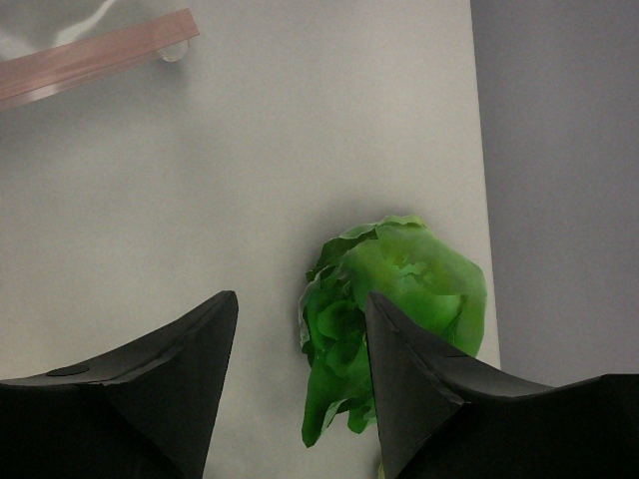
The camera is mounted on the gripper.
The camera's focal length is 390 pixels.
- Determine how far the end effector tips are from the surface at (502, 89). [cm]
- 31.1 centimetres
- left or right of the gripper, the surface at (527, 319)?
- right
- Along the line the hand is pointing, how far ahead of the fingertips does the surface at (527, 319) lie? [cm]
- 12.0 centimetres
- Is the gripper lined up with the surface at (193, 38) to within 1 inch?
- no
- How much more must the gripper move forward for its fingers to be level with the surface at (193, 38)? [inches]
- 6.4 inches
